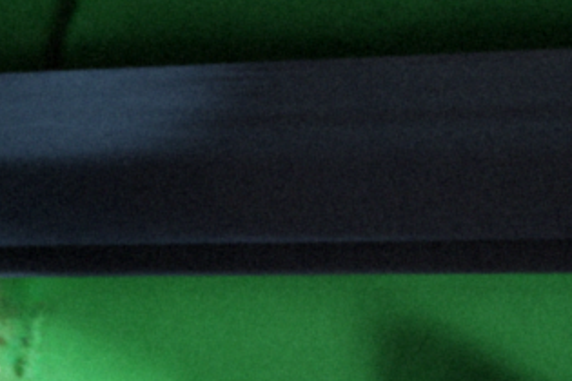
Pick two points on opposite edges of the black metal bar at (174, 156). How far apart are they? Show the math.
True span ~ 4.3 cm
Edge pixels: (172, 65), (176, 243)
Span in the image = sqrt((176 - 172)**2 + (243 - 65)**2) = 178 px
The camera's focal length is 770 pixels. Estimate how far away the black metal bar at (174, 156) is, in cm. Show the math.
Distance from the camera = focal length * true span / span in the image = 770 * 4.3 / 178 = 18.6 cm
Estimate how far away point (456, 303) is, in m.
0.205
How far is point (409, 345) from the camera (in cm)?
20.7
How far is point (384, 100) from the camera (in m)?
0.179
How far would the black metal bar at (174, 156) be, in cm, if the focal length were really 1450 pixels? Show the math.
Distance from the camera = focal length * true span / span in the image = 1450 * 4.3 / 178 = 35.0 cm
